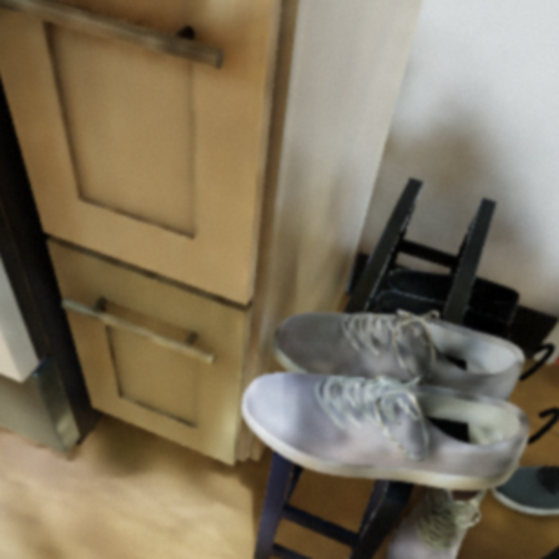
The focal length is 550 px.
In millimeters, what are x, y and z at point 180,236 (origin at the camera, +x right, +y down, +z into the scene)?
(-96, -30, 540)

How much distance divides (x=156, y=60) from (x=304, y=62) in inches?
4.35

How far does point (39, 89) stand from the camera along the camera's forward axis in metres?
0.507

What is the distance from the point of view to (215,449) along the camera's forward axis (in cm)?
74.6

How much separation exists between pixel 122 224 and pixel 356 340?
0.278 meters

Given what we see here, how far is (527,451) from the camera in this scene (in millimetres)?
982

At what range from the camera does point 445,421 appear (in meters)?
0.574

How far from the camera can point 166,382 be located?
70.6 centimetres

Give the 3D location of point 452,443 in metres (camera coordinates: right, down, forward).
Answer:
(0.166, 0.164, 0.510)

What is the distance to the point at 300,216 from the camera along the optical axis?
0.620m

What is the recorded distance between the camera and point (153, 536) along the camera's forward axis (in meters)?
0.772

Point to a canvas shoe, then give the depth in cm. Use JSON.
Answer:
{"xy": [443, 521], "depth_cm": 77.8}

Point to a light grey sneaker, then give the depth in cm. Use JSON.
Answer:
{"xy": [314, 425], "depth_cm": 53.5}

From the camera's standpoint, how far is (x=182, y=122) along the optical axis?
1.579 feet
